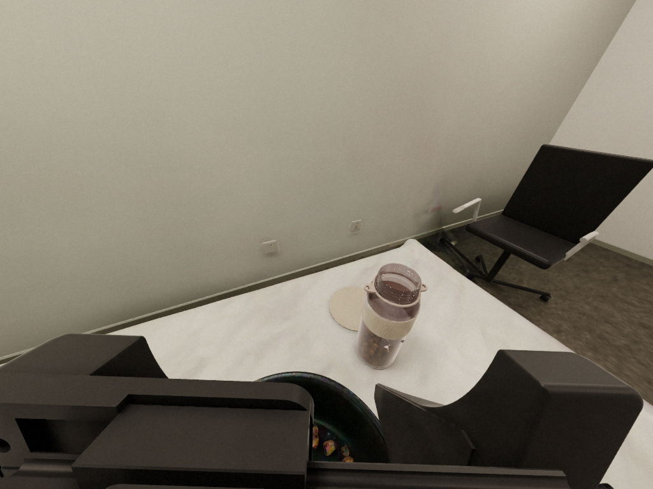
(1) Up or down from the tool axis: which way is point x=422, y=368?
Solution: Move the gripper down.
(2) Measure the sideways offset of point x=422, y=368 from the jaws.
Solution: It's 18.0 cm right.
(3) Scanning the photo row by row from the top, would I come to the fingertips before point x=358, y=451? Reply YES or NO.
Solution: YES.
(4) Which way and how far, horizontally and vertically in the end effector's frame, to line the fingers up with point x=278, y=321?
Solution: Shift 10.1 cm left and 14.9 cm down.
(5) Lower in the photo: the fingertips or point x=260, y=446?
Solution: In the photo, point x=260, y=446 appears lower than the fingertips.
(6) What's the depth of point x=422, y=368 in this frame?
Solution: 37.9 cm from the camera.
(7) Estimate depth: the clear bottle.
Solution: Maybe 28.7 cm.
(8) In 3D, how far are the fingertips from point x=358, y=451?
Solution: roughly 15.1 cm
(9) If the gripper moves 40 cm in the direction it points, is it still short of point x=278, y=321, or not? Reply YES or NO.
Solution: NO
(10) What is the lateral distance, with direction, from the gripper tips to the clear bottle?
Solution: Estimate: 9.0 cm right.
